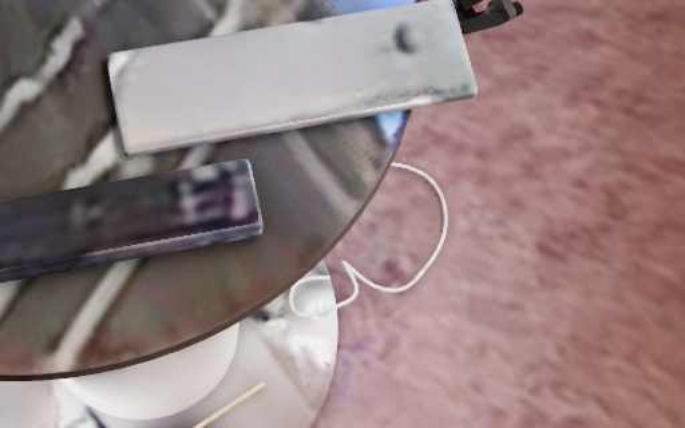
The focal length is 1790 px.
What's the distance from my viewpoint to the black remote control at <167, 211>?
108.7 centimetres or so.
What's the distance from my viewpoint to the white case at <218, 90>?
113.7 centimetres or so.
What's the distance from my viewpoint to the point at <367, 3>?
117.9 centimetres or so.
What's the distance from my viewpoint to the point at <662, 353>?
162.1 centimetres or so.
